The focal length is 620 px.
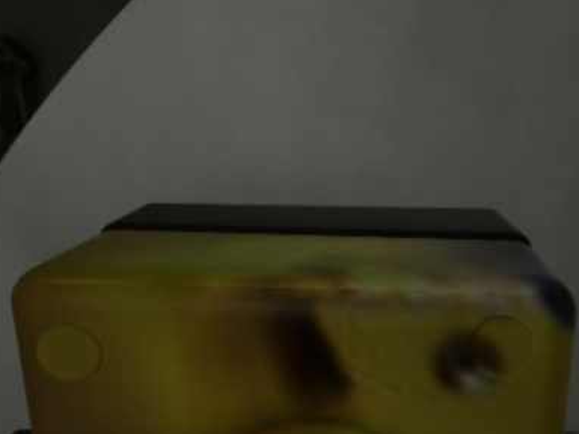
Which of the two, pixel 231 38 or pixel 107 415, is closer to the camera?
pixel 107 415

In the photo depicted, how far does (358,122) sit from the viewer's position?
21.2 cm

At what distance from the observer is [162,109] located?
21.7 cm

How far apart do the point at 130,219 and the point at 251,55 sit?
113 mm

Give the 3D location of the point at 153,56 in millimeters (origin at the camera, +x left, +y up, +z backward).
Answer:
(45, 53, -214)

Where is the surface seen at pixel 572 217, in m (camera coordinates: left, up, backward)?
(-0.099, 0.000, -0.212)

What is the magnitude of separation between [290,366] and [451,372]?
2.1 cm

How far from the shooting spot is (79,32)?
953 millimetres

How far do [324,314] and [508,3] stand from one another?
163 millimetres

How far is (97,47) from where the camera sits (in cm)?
21.5

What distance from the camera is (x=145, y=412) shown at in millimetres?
81

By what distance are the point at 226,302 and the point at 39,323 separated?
2.4 cm

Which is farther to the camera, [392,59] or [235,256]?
[392,59]

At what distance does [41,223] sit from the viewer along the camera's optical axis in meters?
0.228

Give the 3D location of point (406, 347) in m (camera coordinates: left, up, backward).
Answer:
(-0.015, -0.016, -0.077)

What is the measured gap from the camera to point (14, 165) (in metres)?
0.225

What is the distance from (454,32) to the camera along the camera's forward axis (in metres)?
0.204

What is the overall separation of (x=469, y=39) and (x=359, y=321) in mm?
154

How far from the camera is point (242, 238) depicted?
99 millimetres

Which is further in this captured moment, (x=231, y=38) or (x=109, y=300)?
(x=231, y=38)

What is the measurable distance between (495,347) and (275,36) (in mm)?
156
